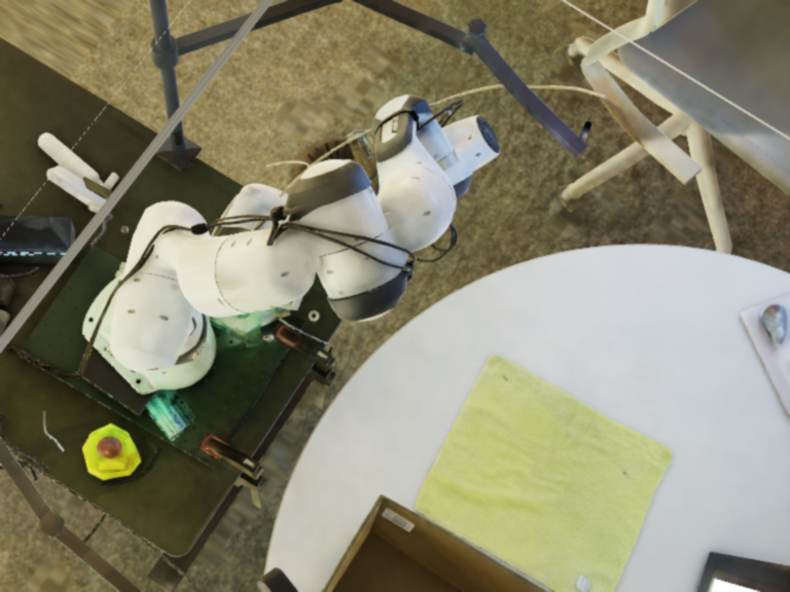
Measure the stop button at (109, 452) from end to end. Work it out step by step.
Physical size ≈ 8.2 cm
Edge pixels: (86, 464), (133, 442)
Size in pixels = √((133 - 86)² + (464 - 442)²) = 52 px
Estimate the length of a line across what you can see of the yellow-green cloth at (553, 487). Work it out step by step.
Physical size ≈ 36.6 cm
Edge pixels: (450, 430), (638, 534)
Size in pixels = √((638 - 450)² + (534 - 430)²) = 215 px
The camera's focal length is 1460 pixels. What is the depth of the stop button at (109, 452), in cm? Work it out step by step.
Distance from the camera = focal length × physical size / size in pixels = 1460 × 8.2 / 52 = 230.2 cm
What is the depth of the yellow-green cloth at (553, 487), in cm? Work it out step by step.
Distance from the camera = focal length × physical size / size in pixels = 1460 × 36.6 / 215 = 248.5 cm
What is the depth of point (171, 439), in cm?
239.6
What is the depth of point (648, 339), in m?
2.602
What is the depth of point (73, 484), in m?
2.397
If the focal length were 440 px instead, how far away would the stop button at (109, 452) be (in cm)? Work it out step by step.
Distance from the camera = focal length × physical size / size in pixels = 440 × 8.2 / 52 = 69.4 cm
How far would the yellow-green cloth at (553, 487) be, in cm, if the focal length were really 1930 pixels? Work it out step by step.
Distance from the camera = focal length × physical size / size in pixels = 1930 × 36.6 / 215 = 328.5 cm
